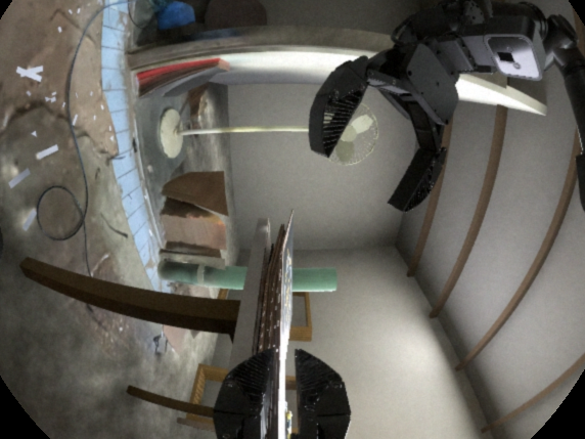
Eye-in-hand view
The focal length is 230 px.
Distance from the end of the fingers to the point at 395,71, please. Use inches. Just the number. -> 10.6
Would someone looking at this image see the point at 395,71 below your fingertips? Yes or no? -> No.
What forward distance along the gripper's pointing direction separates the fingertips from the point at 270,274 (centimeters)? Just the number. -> 14.5
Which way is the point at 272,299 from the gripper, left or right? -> left
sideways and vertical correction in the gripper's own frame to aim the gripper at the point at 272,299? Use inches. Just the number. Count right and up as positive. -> -0.6, 0.6
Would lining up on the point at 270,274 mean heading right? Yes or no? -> No.
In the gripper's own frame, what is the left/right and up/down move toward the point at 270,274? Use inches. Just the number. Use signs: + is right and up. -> -0.8, 1.4
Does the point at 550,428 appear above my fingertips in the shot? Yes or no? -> No.
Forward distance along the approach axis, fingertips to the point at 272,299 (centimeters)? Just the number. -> 10.6
